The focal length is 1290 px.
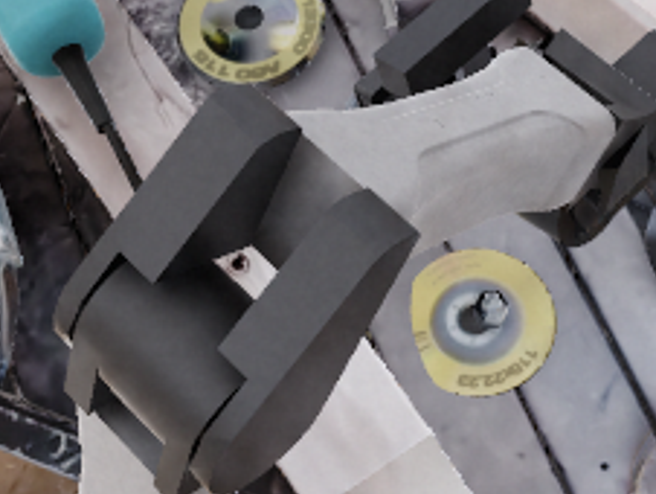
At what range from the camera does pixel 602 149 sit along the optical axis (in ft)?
1.946

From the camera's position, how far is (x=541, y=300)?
848 millimetres

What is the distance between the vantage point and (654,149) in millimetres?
692

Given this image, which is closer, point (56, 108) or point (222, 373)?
point (222, 373)

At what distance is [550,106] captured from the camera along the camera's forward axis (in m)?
0.570

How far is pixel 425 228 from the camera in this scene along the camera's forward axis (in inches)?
20.20

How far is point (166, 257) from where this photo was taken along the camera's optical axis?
467 millimetres

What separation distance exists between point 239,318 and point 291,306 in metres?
0.034

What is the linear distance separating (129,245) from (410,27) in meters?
0.258

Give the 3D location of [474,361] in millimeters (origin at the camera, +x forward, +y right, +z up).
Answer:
(837, 96, -75)

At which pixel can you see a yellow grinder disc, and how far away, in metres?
(239, 59), 0.934 metres

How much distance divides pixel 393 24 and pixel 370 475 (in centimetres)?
37.2

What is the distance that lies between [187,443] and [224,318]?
4.6cm

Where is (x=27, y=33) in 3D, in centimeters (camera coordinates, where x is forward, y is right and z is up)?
(72.3, -16.5, 11.7)

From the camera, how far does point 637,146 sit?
622 mm

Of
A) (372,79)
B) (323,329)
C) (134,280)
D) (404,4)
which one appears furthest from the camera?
(404,4)

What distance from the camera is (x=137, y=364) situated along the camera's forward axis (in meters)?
0.470

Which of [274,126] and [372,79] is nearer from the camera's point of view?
[274,126]

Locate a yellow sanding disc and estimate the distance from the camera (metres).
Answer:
(521, 347), 0.837 metres
